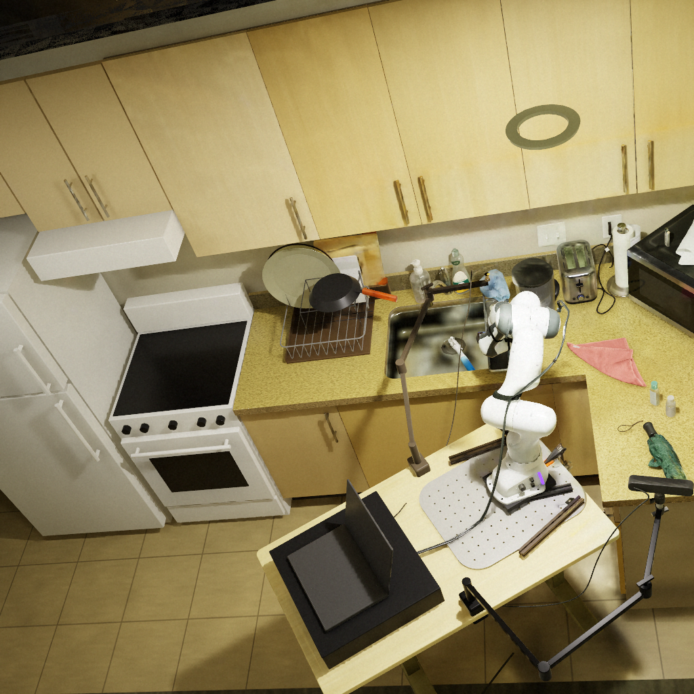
Measured from the camera, the laptop located at (339, 579) is 10.2 feet away.
Of the cabinet door located at (315, 115) and the pan located at (339, 286), the more remote from the camera is the pan.
The offset in depth of pixel (242, 299) relative to pixel (609, 478) is 3.4 feet.
Of pixel (448, 49) and pixel (7, 273), the one farther from the camera is pixel (7, 273).
Pixel (401, 4) appears at a camera distance of 9.5 feet.
